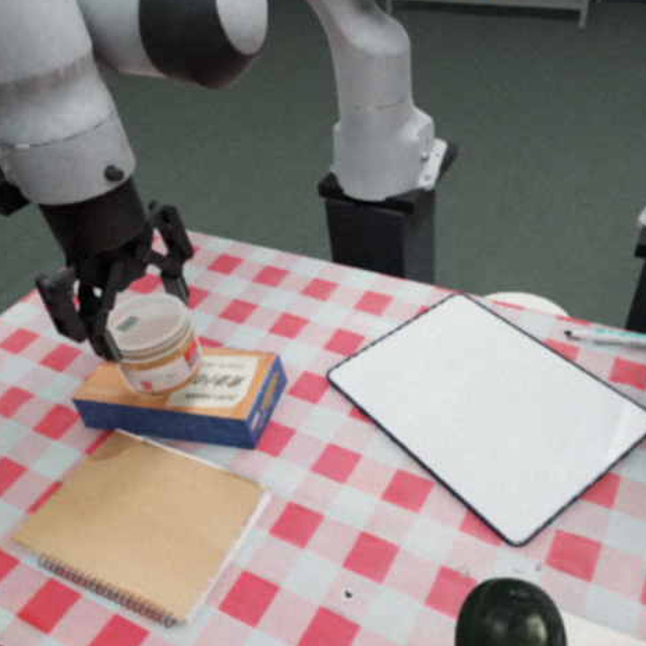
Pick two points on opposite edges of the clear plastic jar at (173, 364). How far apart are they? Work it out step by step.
Actual span ≈ 7.8 cm
Endpoints: (128, 386), (201, 351)
Span in the image = √((201 − 128)² + (386 − 351)²) = 81 px
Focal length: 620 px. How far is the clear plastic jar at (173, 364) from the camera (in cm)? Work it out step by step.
Depth = focal length × actual span / span in the image = 620 × 7.8 / 81 = 59.7 cm
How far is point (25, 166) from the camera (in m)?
0.436
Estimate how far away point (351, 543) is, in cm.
58.6
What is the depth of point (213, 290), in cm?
87.8
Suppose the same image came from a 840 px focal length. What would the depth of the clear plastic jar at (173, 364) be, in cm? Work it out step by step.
Depth = focal length × actual span / span in the image = 840 × 7.8 / 81 = 80.9 cm
